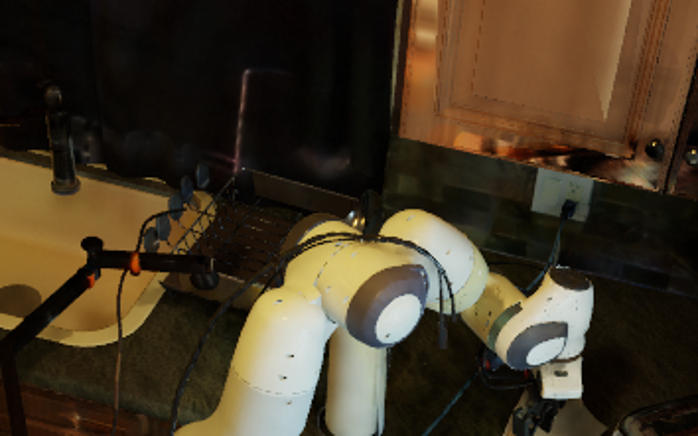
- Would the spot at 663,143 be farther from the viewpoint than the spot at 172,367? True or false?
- False.
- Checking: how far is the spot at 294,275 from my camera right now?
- Close to 4.9 feet.
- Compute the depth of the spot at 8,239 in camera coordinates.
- 9.1 feet or so.
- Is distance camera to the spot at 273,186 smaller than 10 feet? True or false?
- True.
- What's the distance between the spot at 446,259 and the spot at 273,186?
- It's about 3.2 feet.
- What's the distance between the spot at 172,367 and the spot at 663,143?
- About 3.2 feet, straight-line.
